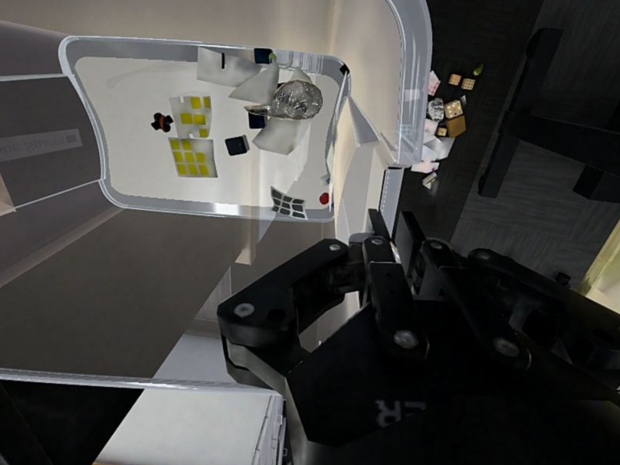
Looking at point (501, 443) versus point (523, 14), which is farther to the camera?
point (523, 14)

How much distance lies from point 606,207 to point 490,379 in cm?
175.7

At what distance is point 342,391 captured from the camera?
2.58 inches

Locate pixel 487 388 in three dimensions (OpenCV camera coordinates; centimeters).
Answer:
(4.3, 3.7, 6.5)

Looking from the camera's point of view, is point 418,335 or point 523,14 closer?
point 418,335

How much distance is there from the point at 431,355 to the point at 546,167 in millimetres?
1529

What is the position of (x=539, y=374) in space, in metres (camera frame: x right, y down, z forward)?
(0.058, 0.036, 0.068)

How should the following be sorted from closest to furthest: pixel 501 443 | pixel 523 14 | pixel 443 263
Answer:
pixel 501 443 < pixel 443 263 < pixel 523 14

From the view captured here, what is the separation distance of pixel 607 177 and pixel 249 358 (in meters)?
1.41

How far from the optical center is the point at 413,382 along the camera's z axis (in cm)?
6.7

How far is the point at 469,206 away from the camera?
1.31 metres

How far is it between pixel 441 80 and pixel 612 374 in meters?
1.29

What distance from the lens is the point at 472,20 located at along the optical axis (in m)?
0.99

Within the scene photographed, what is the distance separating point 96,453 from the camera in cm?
26.6

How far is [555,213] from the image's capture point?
1.26 metres

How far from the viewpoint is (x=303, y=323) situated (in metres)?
0.11

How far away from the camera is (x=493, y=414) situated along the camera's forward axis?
3.7 cm
